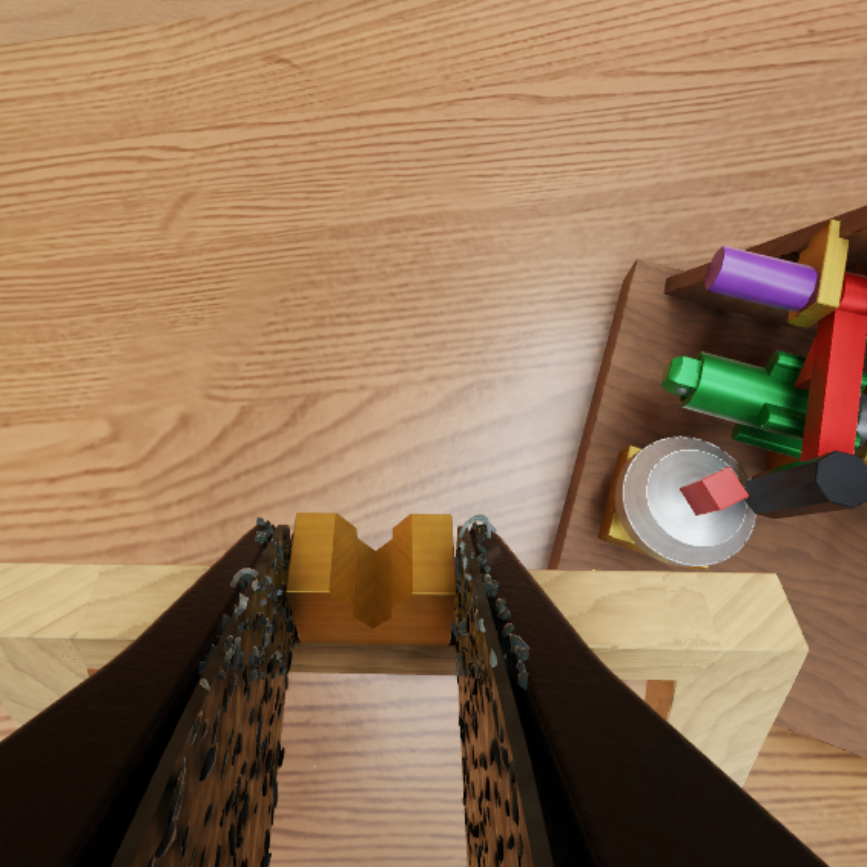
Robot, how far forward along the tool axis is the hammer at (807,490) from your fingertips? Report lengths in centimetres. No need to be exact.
7 cm
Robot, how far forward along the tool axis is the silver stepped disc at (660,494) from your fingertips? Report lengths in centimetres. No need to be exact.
10 cm
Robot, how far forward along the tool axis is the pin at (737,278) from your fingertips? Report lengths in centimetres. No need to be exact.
11 cm
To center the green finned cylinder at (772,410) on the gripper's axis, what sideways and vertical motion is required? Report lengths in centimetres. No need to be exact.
Right 12 cm; down 4 cm
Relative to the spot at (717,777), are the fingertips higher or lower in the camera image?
Higher
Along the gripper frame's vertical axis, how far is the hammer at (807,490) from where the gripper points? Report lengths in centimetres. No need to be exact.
Down 4 cm
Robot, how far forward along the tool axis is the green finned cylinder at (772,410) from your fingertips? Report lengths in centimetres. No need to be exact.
10 cm
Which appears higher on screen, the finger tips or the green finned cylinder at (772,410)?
The green finned cylinder at (772,410)
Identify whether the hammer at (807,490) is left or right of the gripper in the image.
Right
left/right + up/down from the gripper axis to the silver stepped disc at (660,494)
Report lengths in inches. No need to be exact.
Right 4 in; down 3 in
